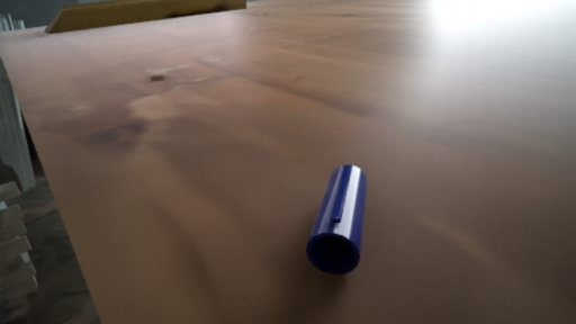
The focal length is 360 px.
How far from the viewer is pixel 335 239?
4.46 inches

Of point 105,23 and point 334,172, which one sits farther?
point 105,23

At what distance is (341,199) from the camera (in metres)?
0.106

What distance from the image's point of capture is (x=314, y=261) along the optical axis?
0.334 ft

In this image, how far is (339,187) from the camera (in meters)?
0.112

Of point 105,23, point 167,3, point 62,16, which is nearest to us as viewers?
point 62,16

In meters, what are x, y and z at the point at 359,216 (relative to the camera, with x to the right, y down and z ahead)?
(0.021, 0.016, 0.107)

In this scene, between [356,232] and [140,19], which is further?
[140,19]

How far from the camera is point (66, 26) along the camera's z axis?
757 millimetres

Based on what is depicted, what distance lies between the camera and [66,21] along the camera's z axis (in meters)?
0.752

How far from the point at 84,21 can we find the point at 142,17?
11.9cm

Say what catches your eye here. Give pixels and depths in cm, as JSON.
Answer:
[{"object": "blue pen cap", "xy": [334, 258], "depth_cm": 10.6}]

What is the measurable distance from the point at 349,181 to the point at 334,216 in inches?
0.83

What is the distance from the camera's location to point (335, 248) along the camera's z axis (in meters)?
0.110

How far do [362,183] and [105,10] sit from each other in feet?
2.792

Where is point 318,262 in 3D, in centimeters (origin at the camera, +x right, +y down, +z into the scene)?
(0.9, 2.8, 10.3)

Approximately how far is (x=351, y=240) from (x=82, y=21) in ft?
2.851

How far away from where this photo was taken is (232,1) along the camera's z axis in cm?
94.3
